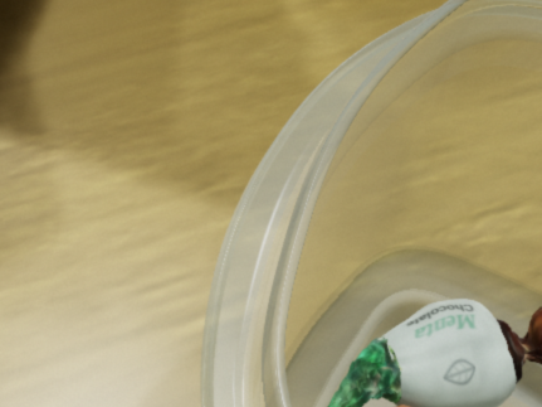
> I want the one farther from the camera, the spot at pixel (27, 272) or the spot at pixel (184, 10).
The spot at pixel (184, 10).
> Can you tell how far the spot at pixel (164, 222) is from the camera?
Approx. 24.6 centimeters.
> How much distance lies between the spot at pixel (1, 136) and the spot at pixel (22, 77), point to point?
Approx. 1.5 centimeters.
> Depth estimate for the spot at pixel (84, 144), please.
Approx. 25.0 centimeters.
> Could you check if the spot at pixel (301, 48) is closer to the camera than 69 centimeters?
Yes.
> If I'm looking through this camera, how far away is the spot at pixel (22, 77)?
Approx. 25.4 centimeters.
